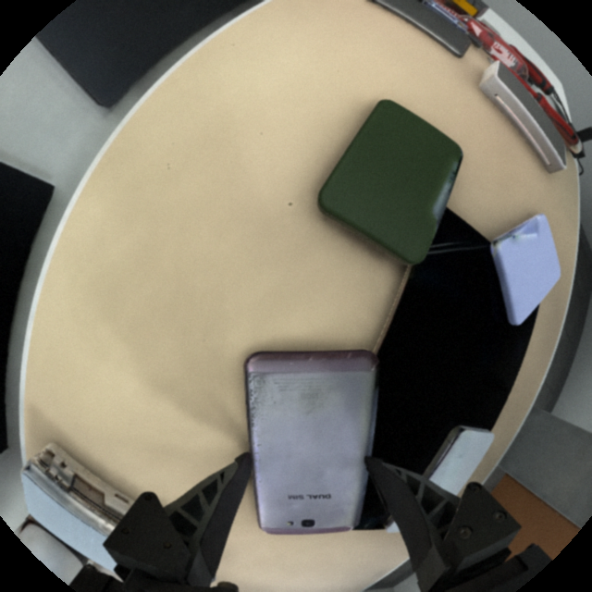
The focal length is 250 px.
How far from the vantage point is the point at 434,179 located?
12.1 centimetres

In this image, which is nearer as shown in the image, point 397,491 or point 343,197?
point 397,491

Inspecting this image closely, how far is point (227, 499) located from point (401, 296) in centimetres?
13.2

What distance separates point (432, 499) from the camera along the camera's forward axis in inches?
2.94

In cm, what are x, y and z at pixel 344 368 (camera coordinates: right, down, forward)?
(2.4, 3.6, 12.2)

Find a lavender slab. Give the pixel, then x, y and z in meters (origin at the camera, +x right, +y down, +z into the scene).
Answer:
(521,255), at (0.167, -0.030, 0.135)

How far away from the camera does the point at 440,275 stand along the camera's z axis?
133 millimetres

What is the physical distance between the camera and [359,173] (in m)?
0.120

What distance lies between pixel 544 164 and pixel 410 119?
20.5 cm

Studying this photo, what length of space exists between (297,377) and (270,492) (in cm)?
8.1

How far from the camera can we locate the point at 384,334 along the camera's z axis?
131 millimetres

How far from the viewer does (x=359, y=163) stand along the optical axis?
0.393 ft

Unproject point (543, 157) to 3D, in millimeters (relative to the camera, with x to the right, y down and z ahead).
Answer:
(264, -148, 148)

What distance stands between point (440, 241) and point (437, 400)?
4.01 inches

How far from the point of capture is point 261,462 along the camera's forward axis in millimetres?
122

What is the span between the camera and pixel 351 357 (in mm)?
122

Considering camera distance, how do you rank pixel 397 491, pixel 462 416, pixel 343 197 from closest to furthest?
1. pixel 397 491
2. pixel 343 197
3. pixel 462 416

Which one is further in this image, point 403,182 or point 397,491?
point 403,182

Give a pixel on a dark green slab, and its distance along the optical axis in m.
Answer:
(415, 160), 0.121 m
